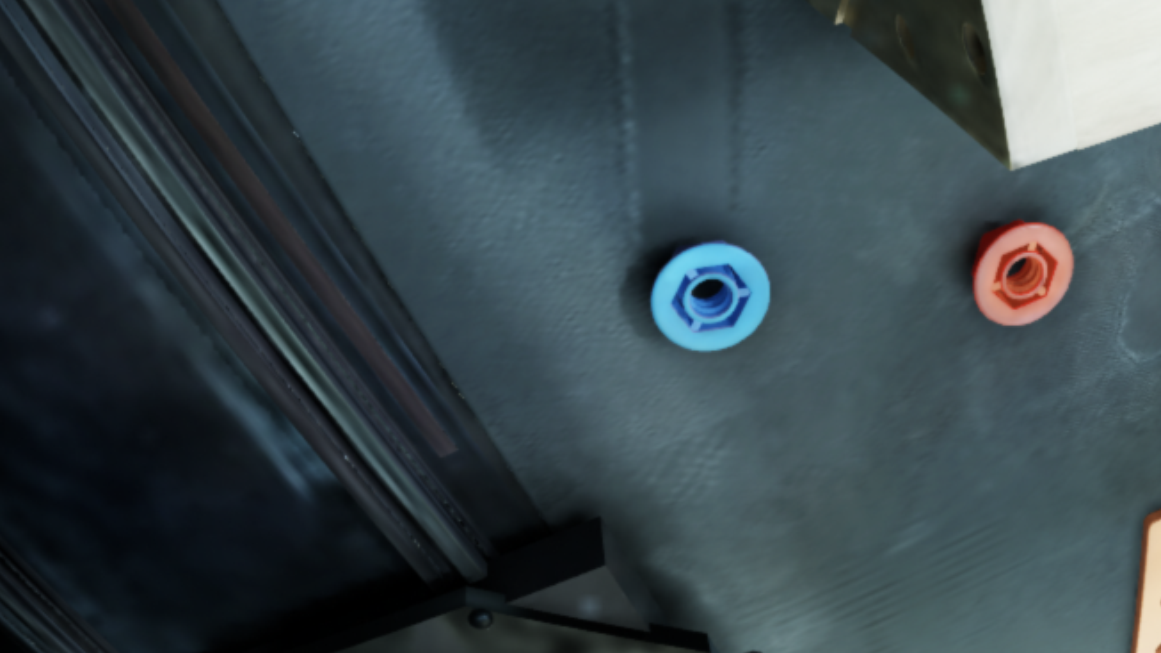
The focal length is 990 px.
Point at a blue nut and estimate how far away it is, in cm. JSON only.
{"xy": [735, 312], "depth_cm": 28.4}
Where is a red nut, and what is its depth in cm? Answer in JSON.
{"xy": [1010, 306], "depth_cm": 27.9}
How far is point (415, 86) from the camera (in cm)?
25.9
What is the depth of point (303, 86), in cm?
25.7
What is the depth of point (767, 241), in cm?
28.2
